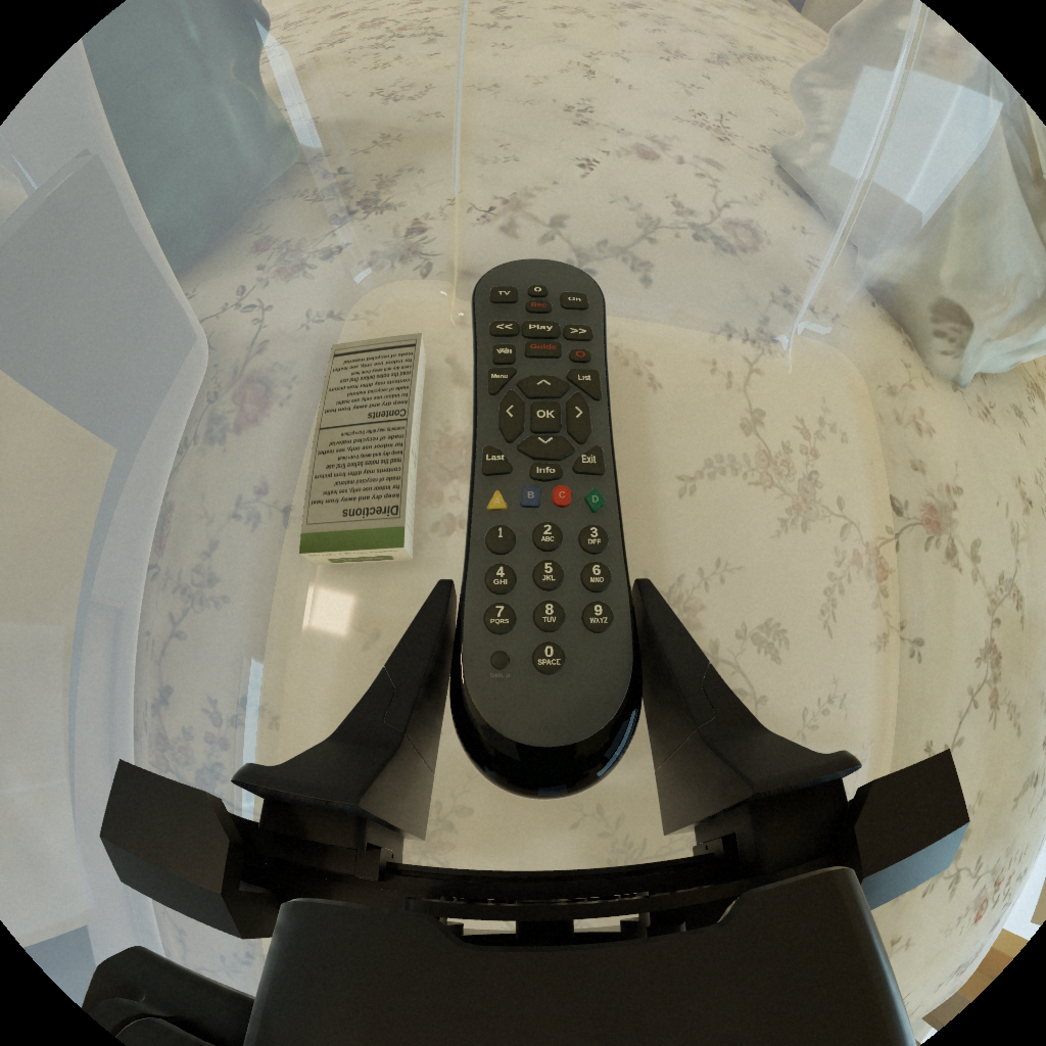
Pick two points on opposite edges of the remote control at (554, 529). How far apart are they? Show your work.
Actual size ≈ 4.4 cm
Endpoints: (465, 529), (624, 529)
Size in pixels = 624 - 465 = 159 px
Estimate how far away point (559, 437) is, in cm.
13.4
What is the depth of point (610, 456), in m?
0.134
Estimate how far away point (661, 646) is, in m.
0.106
